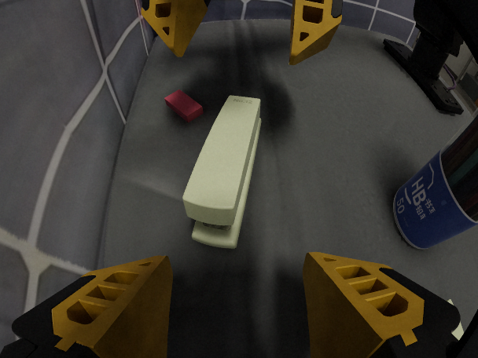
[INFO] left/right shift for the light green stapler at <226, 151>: 0.3 in left.
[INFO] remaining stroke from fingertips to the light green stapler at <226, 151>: 2.1 in.
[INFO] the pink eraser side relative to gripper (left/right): Left.
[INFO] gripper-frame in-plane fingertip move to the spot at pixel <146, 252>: 2.5 in left, 1.4 in down.
